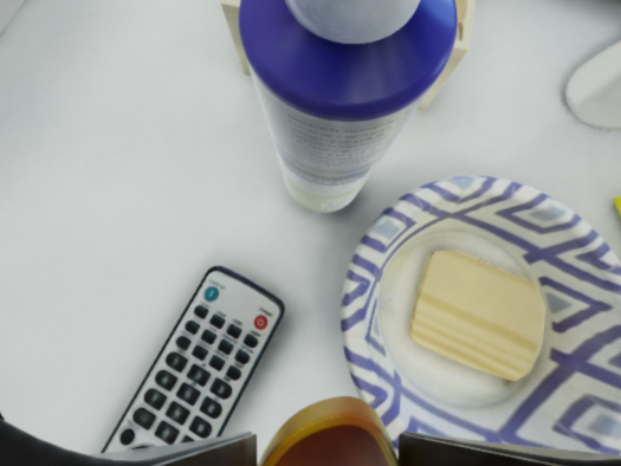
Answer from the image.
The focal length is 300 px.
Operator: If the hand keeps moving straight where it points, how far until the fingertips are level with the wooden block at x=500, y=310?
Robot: 9.0 centimetres
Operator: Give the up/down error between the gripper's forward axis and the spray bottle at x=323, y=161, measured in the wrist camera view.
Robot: 7.8 centimetres up
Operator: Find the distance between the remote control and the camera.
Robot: 15.6 centimetres
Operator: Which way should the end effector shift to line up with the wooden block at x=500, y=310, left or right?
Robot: Right
